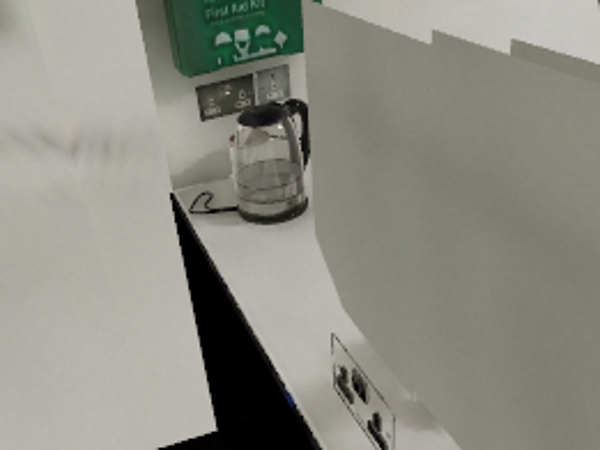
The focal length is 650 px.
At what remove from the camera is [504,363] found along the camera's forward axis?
0.430 metres

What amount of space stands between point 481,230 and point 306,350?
717mm

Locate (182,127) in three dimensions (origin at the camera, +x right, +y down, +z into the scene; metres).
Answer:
(-0.300, -0.238, 1.652)

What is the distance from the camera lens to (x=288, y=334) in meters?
1.145

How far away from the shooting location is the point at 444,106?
1.428ft

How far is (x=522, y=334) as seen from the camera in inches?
15.96

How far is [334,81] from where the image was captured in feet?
1.911

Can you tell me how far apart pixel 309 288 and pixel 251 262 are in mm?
161

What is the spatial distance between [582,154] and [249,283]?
39.49 inches

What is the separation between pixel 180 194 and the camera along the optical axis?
5.570ft

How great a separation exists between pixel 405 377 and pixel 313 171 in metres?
0.228

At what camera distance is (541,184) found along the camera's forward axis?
36.6 centimetres

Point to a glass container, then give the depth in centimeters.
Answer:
[272, 141], 143.4 centimeters

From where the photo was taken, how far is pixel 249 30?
154.2 cm

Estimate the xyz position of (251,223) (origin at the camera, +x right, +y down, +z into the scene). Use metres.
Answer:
(-0.118, 0.002, 1.521)
